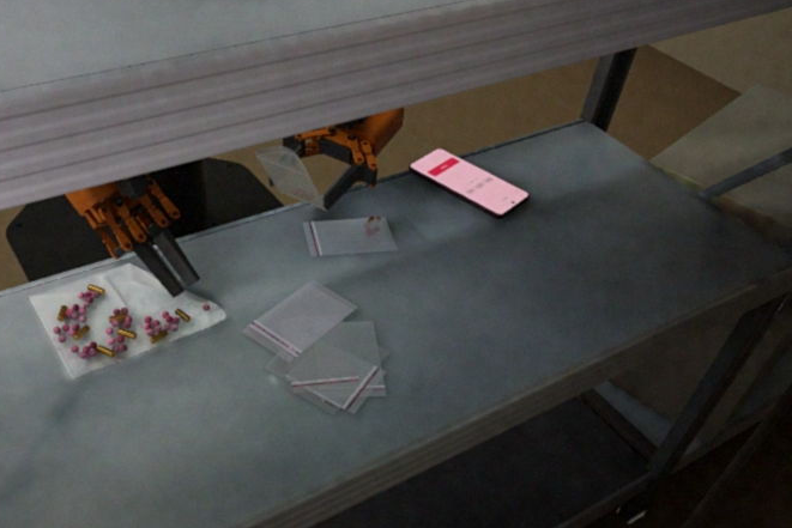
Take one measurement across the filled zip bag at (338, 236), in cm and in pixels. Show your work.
Actual size ≈ 10.4 cm
Endpoints: (306, 239), (390, 233)
Size in pixels = √((390 - 306)² + (239 - 233)²) = 84 px
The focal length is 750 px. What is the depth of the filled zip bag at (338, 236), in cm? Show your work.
Distance = focal length · actual size / size in pixels = 750 · 10.4 / 84 = 92.9 cm
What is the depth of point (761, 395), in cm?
146.2
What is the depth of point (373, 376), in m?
0.774
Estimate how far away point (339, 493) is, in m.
0.692
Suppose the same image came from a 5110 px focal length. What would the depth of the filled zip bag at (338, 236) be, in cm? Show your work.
Distance = focal length · actual size / size in pixels = 5110 · 10.4 / 84 = 632.7 cm
